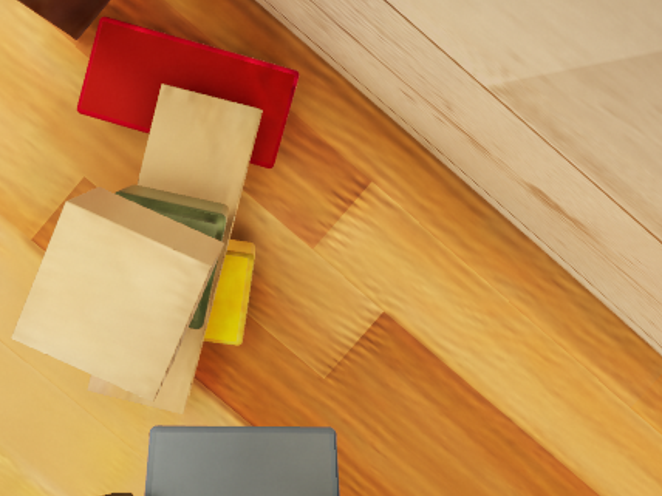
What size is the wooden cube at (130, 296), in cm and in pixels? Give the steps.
True span ≈ 3.0 cm
Edge pixels: (43, 257), (190, 323)
Apparent span = sqrt((190 - 43)^2 + (323 - 257)^2) = 161 px
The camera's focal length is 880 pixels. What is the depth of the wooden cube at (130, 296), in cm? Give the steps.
Depth = focal length * true span / apparent span = 880 * 3.0 / 161 = 16.4 cm
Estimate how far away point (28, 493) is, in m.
0.299
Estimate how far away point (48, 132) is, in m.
0.288
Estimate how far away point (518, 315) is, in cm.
29.3
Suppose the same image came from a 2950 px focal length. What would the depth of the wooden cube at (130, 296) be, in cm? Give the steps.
Depth = focal length * true span / apparent span = 2950 * 3.0 / 161 = 55.0 cm
